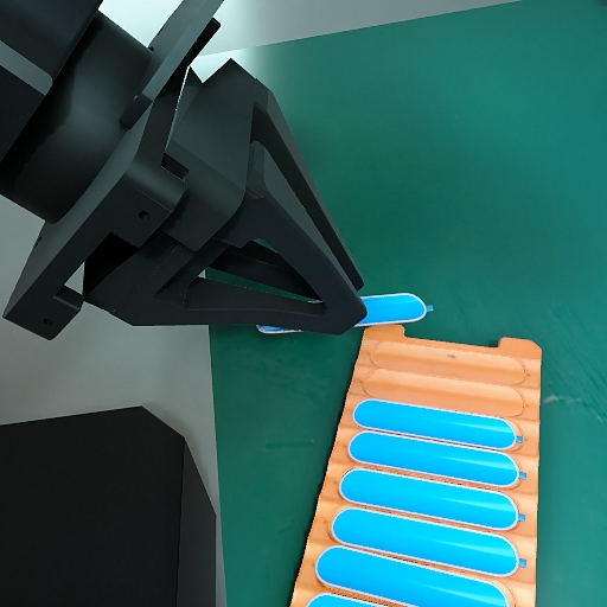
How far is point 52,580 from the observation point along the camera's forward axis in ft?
2.388

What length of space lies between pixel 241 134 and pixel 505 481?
0.491 ft

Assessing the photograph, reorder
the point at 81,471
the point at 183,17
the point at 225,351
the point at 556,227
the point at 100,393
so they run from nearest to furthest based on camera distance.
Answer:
the point at 183,17 < the point at 225,351 < the point at 556,227 < the point at 81,471 < the point at 100,393

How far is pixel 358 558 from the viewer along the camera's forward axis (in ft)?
0.712

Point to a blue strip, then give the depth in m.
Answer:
(391,302), 0.240 m

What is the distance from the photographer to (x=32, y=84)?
0.138 meters

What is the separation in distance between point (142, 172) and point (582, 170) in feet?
1.032

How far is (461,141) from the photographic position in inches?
16.37

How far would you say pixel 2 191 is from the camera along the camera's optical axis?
173mm

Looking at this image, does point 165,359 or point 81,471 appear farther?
point 165,359

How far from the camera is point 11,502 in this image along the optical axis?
80.5cm

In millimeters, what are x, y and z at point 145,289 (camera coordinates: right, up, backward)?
(-46, 4, -189)

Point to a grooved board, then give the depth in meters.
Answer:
[471, 388], 0.263 meters

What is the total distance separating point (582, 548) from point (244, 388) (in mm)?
146

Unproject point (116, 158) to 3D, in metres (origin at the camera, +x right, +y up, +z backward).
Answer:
(-0.044, 0.034, -0.155)

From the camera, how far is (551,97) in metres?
0.442

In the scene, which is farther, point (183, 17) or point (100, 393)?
point (100, 393)

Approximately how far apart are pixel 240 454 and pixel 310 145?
236 mm

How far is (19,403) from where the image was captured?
1244 millimetres
